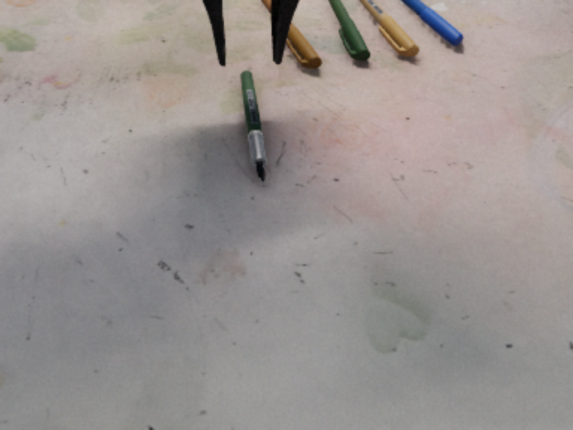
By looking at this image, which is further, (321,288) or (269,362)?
(321,288)

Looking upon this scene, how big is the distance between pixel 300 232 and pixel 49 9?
0.367 metres

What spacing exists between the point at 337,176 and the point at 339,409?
0.523ft

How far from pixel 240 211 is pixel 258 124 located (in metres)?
0.077

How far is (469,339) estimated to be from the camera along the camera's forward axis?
0.838ft

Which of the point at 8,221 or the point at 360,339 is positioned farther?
the point at 8,221

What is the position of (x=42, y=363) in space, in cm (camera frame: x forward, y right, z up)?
(23.0, -12.6, -7.6)

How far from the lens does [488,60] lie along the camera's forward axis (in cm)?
43.7

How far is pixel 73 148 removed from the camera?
13.02 inches

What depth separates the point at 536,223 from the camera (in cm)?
31.2

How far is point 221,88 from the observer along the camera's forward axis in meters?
0.386

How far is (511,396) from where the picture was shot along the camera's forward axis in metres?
0.237

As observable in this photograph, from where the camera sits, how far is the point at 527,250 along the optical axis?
0.297 m

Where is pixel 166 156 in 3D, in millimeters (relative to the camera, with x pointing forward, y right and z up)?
(332, -88, 43)

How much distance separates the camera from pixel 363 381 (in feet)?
0.776

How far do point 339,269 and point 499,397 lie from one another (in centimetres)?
10.4

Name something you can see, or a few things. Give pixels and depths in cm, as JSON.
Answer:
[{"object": "tan pen cap", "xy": [411, 50], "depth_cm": 42.4}, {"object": "blue pen cap", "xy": [445, 33], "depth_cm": 44.7}, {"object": "green pen cap", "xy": [346, 26], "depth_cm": 44.1}, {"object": "mustard brown pen cap", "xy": [308, 53], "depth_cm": 40.5}]

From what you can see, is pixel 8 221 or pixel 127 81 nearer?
pixel 8 221
